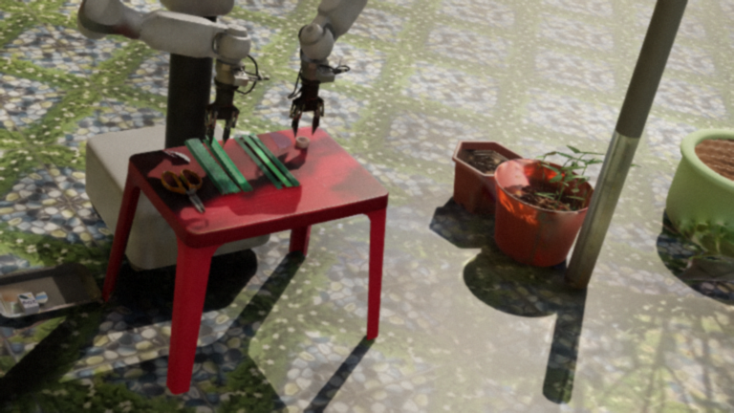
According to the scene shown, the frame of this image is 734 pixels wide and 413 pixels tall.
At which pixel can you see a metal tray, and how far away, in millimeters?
[74, 273], 3156 millimeters

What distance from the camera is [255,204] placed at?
273.4 cm

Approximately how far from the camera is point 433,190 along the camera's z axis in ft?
13.029

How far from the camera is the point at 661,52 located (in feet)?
10.159

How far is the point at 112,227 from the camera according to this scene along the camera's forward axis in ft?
10.625

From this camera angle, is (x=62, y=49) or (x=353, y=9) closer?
(x=353, y=9)

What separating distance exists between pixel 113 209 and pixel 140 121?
3.015 ft

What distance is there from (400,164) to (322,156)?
112.3 cm

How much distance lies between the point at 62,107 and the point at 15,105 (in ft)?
0.574

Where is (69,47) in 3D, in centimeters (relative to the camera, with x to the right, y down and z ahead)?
(-131.2, -70.1, 450.9)

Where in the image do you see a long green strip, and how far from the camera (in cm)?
(237, 173), 284.7 cm

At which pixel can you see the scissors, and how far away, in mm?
[191,190], 2728 mm

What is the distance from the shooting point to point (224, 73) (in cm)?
273.2

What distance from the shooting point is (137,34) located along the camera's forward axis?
2.623 m

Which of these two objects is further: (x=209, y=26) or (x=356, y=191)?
(x=356, y=191)

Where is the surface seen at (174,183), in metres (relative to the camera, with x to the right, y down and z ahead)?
(-0.520, -0.063, 2.760)

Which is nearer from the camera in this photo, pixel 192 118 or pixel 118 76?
pixel 192 118

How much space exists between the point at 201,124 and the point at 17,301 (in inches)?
29.71

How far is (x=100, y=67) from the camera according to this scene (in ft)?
14.414

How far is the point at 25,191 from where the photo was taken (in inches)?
137.67
